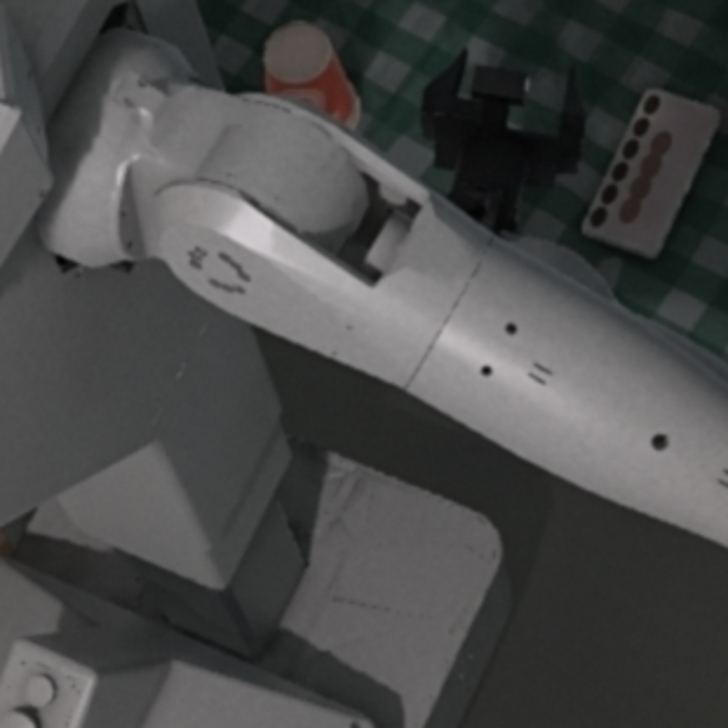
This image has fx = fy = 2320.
Question: What is the true 3D distance from the spot at (437, 522) to the white rectangular block @ (663, 137) in metres? Roughly is fine. Format: JSON
Answer: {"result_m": 0.6}

Question: How far apart are the spot at (510, 217) and the spot at (325, 576) in real space, point to point in metres? Roughly is fine. Format: JSON
Answer: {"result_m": 0.7}

Question: The white rectangular block @ (663, 137) or the spot at (437, 522), farther from camera? Format: JSON
Answer: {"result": "spot at (437, 522)"}

Question: Where along the depth axis is the spot at (325, 576), counting from the camera in metres? Roughly is fine. Format: JSON
Answer: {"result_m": 2.5}

Question: Taking the spot at (19, 12) as the closer one, how much farther is the spot at (292, 609) in metres? Roughly is fine. Format: JSON
Answer: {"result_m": 1.1}

Question: Which is the closer of the two, the spot at (510, 217) or the spot at (548, 299)? Format: JSON
Answer: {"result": "spot at (548, 299)"}

